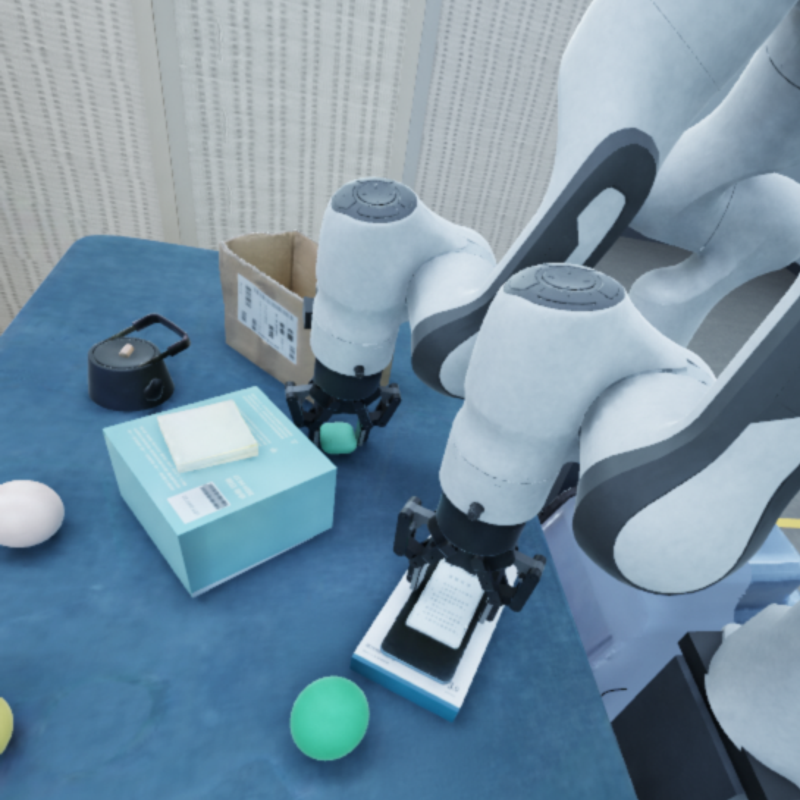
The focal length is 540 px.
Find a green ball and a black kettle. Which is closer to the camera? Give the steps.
Green ball: pixel (336, 705), depth ~ 42.2 cm
Black kettle: pixel (143, 391), depth ~ 67.9 cm
Depths: 42.2 < 67.9
Closer to the camera: green ball
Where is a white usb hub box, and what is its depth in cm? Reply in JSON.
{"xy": [377, 673], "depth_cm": 49.3}
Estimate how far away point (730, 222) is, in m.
0.656
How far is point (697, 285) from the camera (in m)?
0.714
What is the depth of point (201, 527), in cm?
47.5
